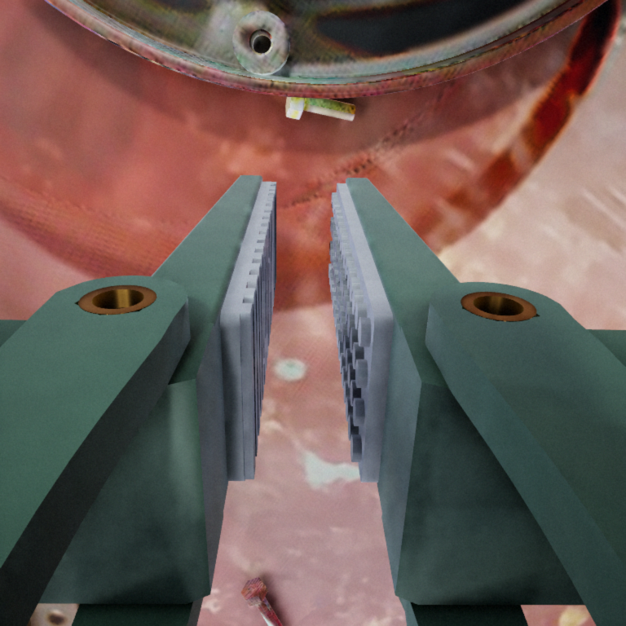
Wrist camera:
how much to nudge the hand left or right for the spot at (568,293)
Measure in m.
right: 0.079 m
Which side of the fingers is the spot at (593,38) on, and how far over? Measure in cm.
right: 7.5 cm
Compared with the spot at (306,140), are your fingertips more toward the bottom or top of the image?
bottom
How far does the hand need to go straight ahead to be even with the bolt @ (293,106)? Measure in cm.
3.4 cm
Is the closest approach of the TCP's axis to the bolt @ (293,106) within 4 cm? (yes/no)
yes
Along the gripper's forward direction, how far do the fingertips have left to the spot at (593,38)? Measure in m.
0.044 m
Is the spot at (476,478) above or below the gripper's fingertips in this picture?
below
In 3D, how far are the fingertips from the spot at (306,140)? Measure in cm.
4.4 cm
